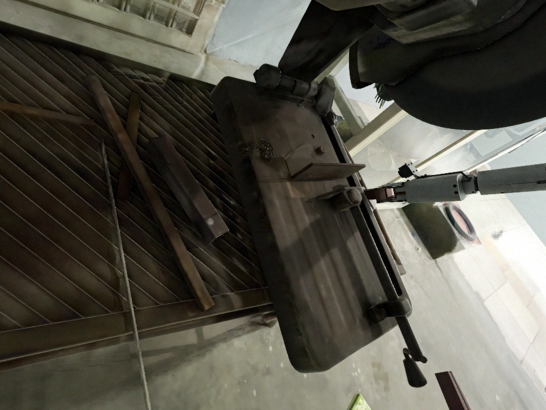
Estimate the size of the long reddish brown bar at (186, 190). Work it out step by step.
True size ≈ 17.3 cm
Endpoints: (152, 138), (218, 238)
Size in the image = √((218 − 152)² + (238 − 138)²) = 120 px
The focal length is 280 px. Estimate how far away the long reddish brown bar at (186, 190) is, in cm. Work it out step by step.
Depth = focal length × true size ÷ size in the image = 280 × 17.3 ÷ 120 = 40.4 cm
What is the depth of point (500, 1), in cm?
33.3
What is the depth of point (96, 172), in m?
0.37
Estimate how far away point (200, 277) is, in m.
0.35
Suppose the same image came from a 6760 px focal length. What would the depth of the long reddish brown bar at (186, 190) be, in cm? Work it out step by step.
Depth = focal length × true size ÷ size in the image = 6760 × 17.3 ÷ 120 = 974.6 cm
